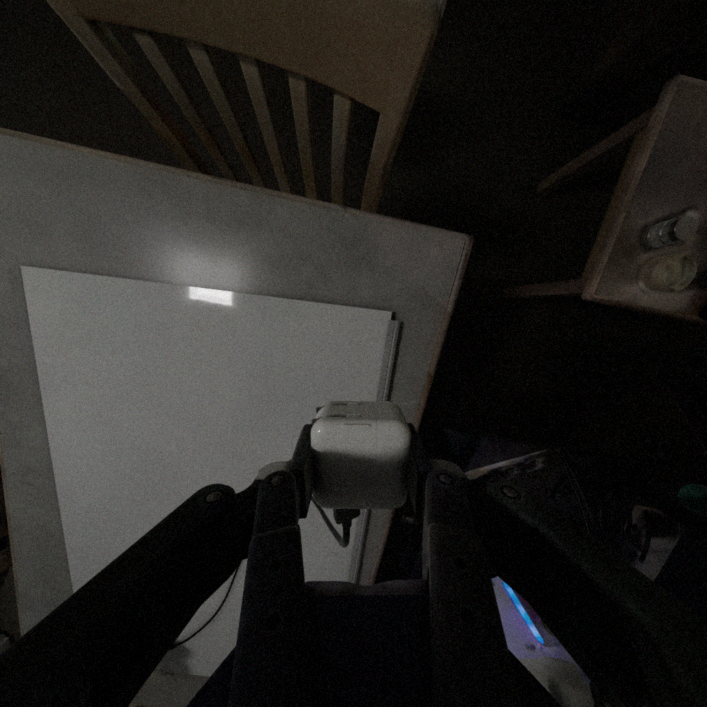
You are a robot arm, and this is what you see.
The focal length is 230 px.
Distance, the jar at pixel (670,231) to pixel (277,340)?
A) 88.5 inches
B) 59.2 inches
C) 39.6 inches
C
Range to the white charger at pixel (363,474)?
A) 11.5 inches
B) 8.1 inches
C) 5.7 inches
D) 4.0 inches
D
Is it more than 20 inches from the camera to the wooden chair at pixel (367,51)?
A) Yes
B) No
B
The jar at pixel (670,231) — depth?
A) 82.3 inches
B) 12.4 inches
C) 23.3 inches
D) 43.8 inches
C
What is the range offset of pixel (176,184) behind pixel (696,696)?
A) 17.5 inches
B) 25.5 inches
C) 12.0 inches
C
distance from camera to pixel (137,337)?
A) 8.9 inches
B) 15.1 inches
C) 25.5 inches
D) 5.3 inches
B
